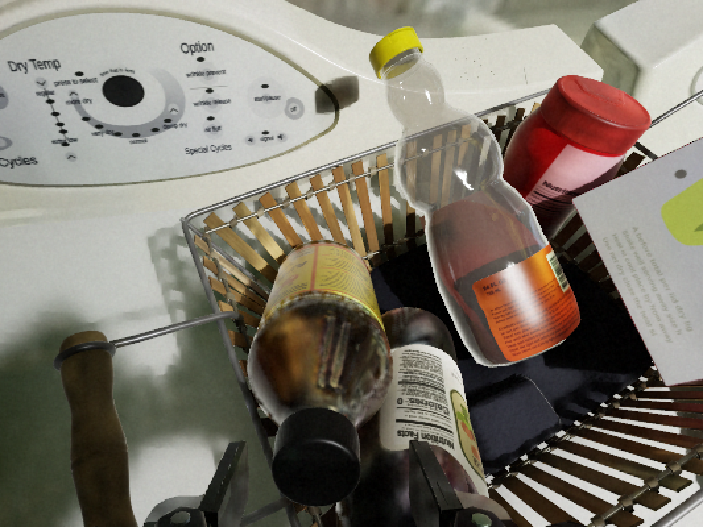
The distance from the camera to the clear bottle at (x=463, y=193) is 0.262 metres.
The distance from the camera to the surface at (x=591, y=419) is 0.281 metres.
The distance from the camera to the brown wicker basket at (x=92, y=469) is 0.142 metres.
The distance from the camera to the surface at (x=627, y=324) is 0.303 metres.
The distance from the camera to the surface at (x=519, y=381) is 0.282 metres.
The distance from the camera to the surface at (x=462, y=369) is 0.296 metres.
